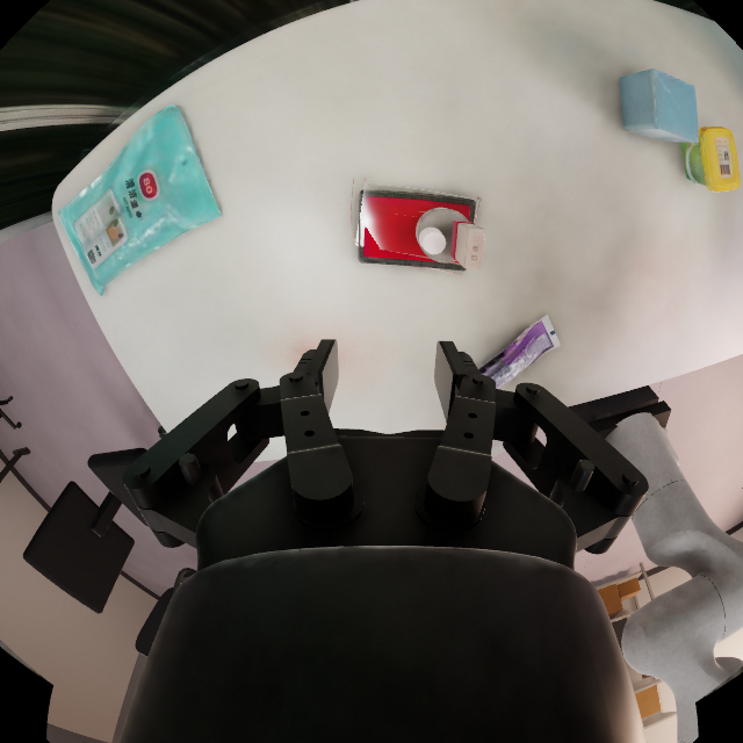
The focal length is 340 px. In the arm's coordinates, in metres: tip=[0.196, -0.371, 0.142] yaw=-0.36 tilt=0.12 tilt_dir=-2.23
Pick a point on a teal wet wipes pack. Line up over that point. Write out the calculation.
Teal wet wipes pack: pixel (154, 203)
Where the gripper would land: (393, 250)
Error right in the image ≈ -0.284 m
Error up in the image ≈ 0.080 m
Image right, in the arm's axes = (cos(yaw), sin(yaw)) = (cos(-0.36), sin(-0.36)) = (0.936, -0.352)
Image up, in the arm's axes = (-sin(yaw), cos(yaw)) = (0.352, 0.936)
Move = error right × image right + error up × image up = -0.284 × (0.936, -0.352) + 0.080 × (0.352, 0.936) = (-0.238, 0.175) m
Target = tip + move = (0.196, -0.371) + (-0.238, 0.175) = (-0.042, -0.196) m
Distance to move = √((-0.238)² + 0.175²) = 0.295 m
Lined up already (within 0.02 m)? 0.295 ≥ 0.02, so no
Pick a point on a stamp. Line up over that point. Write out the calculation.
Stamp: pixel (466, 232)
Where the gripper would land: (393, 250)
Error right in the image ≈ 0.058 m
Error up in the image ≈ 0.040 m
Image right, in the arm's axes = (cos(yaw), sin(yaw)) = (cos(-0.36), sin(-0.36)) = (0.936, -0.352)
Image up, in the arm's axes = (-sin(yaw), cos(yaw)) = (0.352, 0.936)
Move = error right × image right + error up × image up = 0.058 × (0.936, -0.352) + 0.040 × (0.352, 0.936) = (0.068, 0.017) m
Target = tip + move = (0.196, -0.371) + (0.068, 0.017) = (0.264, -0.354) m
Distance to move = √(0.068² + 0.017²) = 0.070 m
Lined up already (within 0.02 m)? 0.070 ≥ 0.02, so no
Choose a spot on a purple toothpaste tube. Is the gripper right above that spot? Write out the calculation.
Purple toothpaste tube: pixel (519, 351)
Where the gripper would land: (393, 250)
Error right in the image ≈ 0.165 m
Error up in the image ≈ -0.116 m
Image right, in the arm's axes = (cos(yaw), sin(yaw)) = (cos(-0.36), sin(-0.36)) = (0.936, -0.352)
Image up, in the arm's axes = (-sin(yaw), cos(yaw)) = (0.352, 0.936)
Move = error right × image right + error up × image up = 0.165 × (0.936, -0.352) + (-0.116) × (0.352, 0.936) = (0.114, -0.167) m
Target = tip + move = (0.196, -0.371) + (0.114, -0.167) = (0.310, -0.538) m
Distance to move = √(0.114² + (-0.167)²) = 0.202 m
Lined up (within 0.02 m)? 0.202 ≥ 0.02, so no
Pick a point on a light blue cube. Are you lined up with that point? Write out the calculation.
Light blue cube: pixel (650, 110)
Where the gripper would land: (393, 250)
Error right in the image ≈ 0.268 m
Error up in the image ≈ 0.203 m
Image right, in the arm's axes = (cos(yaw), sin(yaw)) = (cos(-0.36), sin(-0.36)) = (0.936, -0.352)
Image up, in the arm's axes = (-sin(yaw), cos(yaw)) = (0.352, 0.936)
Move = error right × image right + error up × image up = 0.268 × (0.936, -0.352) + 0.203 × (0.352, 0.936) = (0.322, 0.096) m
Target = tip + move = (0.196, -0.371) + (0.322, 0.096) = (0.518, -0.275) m
Distance to move = √(0.322² + 0.096²) = 0.336 m
Lined up (within 0.02 m)? 0.336 ≥ 0.02, so no
